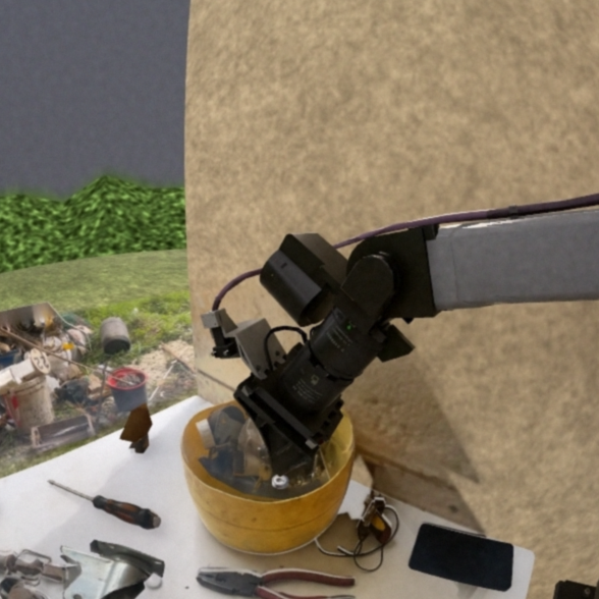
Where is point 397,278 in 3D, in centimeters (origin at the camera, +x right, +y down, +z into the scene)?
(6.3, -1.4, 20.6)

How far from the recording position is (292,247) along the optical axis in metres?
0.289

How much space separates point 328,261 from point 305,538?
0.337 m

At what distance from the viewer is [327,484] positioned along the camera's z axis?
0.324m

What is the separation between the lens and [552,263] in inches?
6.07

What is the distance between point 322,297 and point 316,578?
335mm

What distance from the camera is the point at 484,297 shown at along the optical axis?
0.185m

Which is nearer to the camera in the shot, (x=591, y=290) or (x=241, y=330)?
(x=591, y=290)

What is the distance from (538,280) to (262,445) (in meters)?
0.378

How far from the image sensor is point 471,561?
305mm

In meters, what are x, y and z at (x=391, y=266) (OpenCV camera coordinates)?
(0.059, -0.021, 0.204)

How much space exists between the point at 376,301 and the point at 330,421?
0.153 meters

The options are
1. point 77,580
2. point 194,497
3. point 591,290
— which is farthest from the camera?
point 194,497

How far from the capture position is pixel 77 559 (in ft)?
0.696

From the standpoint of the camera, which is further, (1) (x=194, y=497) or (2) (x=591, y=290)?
(1) (x=194, y=497)

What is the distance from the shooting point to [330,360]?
0.269 meters

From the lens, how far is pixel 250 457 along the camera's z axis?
403 millimetres
